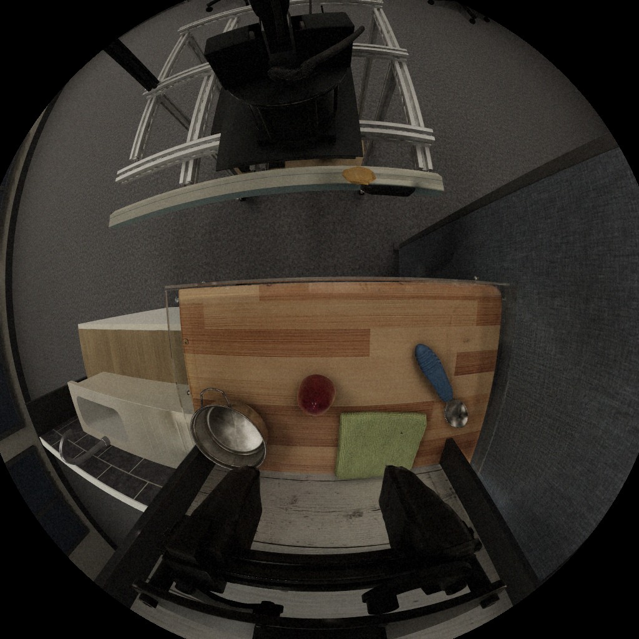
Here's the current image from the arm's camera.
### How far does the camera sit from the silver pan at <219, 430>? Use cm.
Around 27.3 cm

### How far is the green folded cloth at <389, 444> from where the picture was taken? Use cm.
Around 25.9 cm

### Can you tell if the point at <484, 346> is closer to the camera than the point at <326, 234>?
Yes

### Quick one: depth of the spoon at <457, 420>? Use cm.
Around 25.5 cm

